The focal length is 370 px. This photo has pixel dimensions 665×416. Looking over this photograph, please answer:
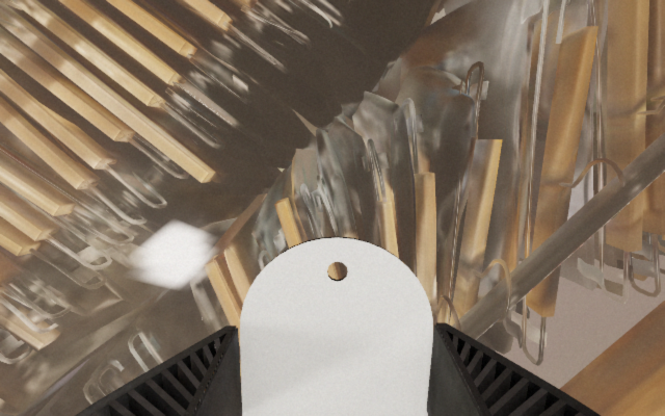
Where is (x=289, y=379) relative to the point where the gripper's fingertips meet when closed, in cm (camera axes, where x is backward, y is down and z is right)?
(0.2, 0.4, -1.2)

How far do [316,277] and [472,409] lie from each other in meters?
0.043

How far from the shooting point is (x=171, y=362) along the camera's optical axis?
0.260 feet

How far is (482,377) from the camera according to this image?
7.4cm

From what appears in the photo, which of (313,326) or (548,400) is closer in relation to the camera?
(548,400)

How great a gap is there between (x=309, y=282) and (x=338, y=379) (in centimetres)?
2.8

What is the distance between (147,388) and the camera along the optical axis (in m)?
0.073

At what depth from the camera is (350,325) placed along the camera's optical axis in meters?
0.095

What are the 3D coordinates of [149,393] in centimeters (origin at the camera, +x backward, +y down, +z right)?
(-7.3, 3.7, -3.7)

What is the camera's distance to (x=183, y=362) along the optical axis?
0.079 m

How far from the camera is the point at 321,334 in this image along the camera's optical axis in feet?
0.312

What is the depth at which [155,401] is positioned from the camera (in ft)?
0.236

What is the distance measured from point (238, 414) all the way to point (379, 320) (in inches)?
1.72

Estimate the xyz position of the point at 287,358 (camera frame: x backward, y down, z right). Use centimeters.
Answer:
(-9.6, 3.9, -1.2)

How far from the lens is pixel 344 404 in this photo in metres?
0.098

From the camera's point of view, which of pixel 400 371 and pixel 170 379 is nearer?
pixel 170 379

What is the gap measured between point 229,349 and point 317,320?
0.074ft

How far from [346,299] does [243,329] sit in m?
0.028

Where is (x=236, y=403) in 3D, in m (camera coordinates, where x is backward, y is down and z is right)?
(-0.093, 0.049, -0.024)

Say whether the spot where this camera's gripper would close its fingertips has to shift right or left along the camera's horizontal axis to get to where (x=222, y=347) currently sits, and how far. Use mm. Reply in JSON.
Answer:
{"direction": "left", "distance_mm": 26}

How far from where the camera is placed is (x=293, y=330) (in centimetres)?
9.5

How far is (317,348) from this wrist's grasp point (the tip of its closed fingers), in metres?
0.007

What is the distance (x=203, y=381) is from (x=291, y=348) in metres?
0.027
